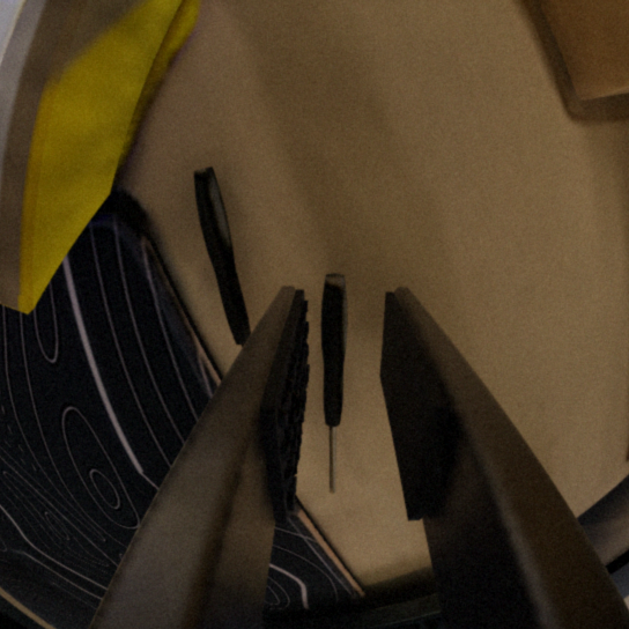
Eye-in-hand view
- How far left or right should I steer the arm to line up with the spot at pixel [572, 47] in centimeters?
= right by 7.1
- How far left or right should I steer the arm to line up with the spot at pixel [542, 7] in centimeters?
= right by 6.4
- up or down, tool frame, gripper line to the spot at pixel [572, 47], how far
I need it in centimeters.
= up by 9.1
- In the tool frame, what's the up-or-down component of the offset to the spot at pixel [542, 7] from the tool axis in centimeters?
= up by 10.6
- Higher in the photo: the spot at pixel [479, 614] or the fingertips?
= the fingertips
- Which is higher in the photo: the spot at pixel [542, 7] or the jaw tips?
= the spot at pixel [542, 7]
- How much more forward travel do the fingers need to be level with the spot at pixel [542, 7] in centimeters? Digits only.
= 1.9
